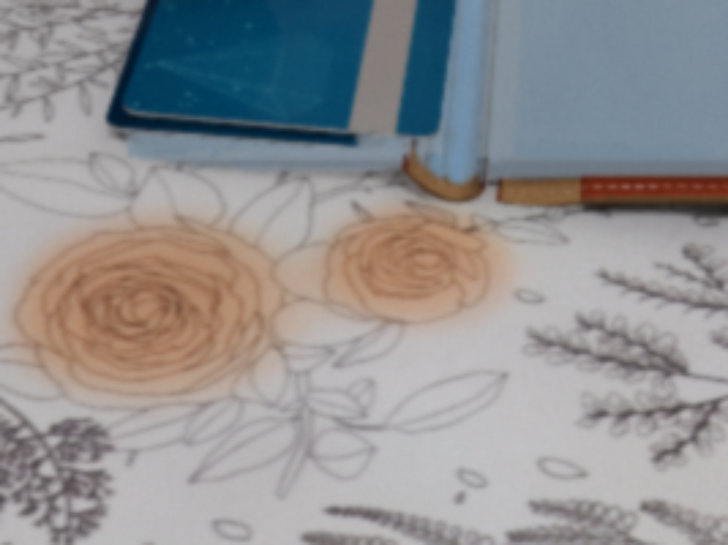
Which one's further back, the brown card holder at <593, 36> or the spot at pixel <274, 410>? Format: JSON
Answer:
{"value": "brown card holder at <593, 36>"}
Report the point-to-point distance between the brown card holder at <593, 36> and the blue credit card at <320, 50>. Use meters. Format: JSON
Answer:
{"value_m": 0.050}
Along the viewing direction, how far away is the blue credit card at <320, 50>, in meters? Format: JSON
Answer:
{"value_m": 0.314}
